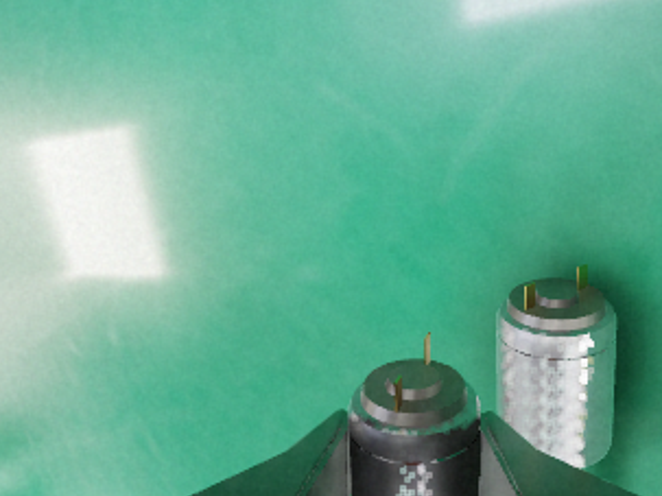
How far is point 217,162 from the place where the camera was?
258 mm

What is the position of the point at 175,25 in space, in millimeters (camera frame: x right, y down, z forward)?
(-43, -62, 251)

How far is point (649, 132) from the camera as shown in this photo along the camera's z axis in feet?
0.531

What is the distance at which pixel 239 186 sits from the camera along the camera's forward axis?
254 millimetres

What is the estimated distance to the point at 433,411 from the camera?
0.135m

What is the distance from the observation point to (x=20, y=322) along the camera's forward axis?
38.3cm

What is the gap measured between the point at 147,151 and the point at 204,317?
0.179 ft

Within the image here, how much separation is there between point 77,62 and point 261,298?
9.9 centimetres

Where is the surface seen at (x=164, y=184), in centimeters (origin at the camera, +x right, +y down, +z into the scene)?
(-5.0, -2.0, 27.9)

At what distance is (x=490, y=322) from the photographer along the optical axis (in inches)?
8.08

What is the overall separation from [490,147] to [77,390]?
0.234 meters

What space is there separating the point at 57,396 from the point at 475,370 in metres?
0.223

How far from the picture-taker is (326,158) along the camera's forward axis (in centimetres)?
22.6

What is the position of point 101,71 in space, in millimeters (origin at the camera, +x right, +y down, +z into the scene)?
(-71, -55, 284)

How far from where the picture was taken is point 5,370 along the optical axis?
410 millimetres

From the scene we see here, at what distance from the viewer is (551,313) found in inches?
6.64
